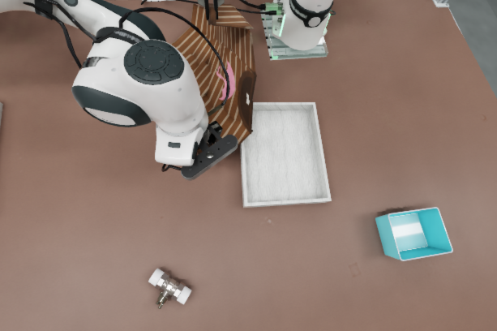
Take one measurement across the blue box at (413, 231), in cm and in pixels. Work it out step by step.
Physical size ≈ 12.3 cm
Edges: (410, 211), (418, 258)
Size in the image = √((418 - 410)² + (258 - 211)²) = 48 px
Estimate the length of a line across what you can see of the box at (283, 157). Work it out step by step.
Physical size ≈ 28.8 cm
Edges: (280, 102), (287, 205)
Size in the image = √((287 - 280)² + (205 - 102)²) = 103 px
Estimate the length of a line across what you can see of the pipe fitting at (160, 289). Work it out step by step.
Physical size ≈ 9.2 cm
Edges: (148, 281), (183, 304)
Size in the image = √((183 - 148)² + (304 - 281)²) = 42 px
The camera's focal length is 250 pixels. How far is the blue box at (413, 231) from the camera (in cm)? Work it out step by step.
Distance = focal length × physical size / size in the image = 250 × 12.3 / 48 = 64.1 cm
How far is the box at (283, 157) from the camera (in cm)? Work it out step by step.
Distance = focal length × physical size / size in the image = 250 × 28.8 / 103 = 69.9 cm
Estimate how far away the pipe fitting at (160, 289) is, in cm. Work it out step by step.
Distance = focal length × physical size / size in the image = 250 × 9.2 / 42 = 54.8 cm
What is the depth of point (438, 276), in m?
0.663
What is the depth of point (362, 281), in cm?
63.5
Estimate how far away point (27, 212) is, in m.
0.593
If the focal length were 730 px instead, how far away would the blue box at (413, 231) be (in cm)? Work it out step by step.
Distance = focal length × physical size / size in the image = 730 × 12.3 / 48 = 187.1 cm
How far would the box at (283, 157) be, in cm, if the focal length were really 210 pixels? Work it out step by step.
Distance = focal length × physical size / size in the image = 210 × 28.8 / 103 = 58.7 cm
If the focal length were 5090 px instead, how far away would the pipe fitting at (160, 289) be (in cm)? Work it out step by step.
Distance = focal length × physical size / size in the image = 5090 × 9.2 / 42 = 1115.0 cm
